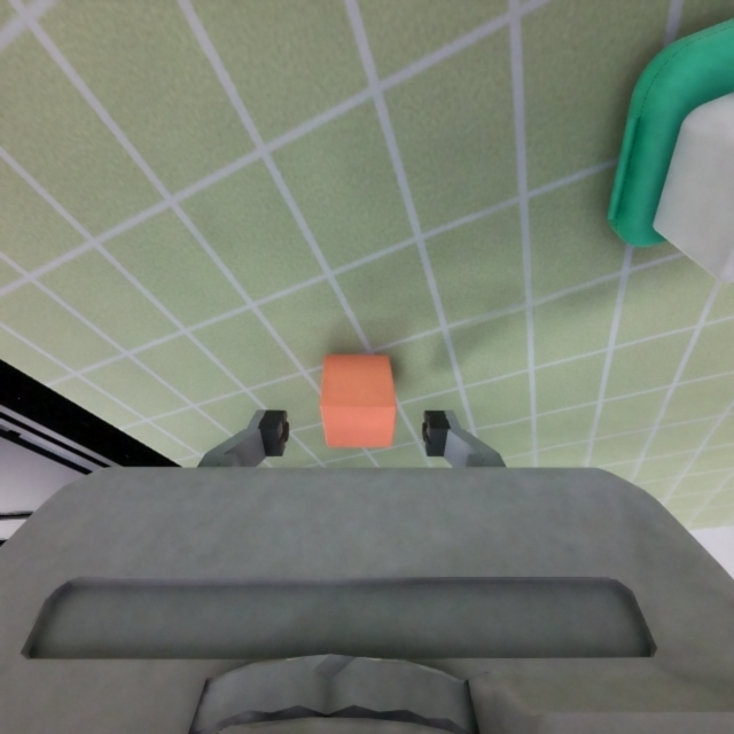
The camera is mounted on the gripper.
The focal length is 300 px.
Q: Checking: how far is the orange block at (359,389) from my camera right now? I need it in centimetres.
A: That's 14.4 centimetres.
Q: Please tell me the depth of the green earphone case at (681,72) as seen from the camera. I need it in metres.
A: I'd estimate 0.075 metres.
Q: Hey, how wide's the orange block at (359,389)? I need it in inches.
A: 1.4 inches
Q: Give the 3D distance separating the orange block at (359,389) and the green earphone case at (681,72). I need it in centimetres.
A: Roughly 13.5 centimetres in a straight line.
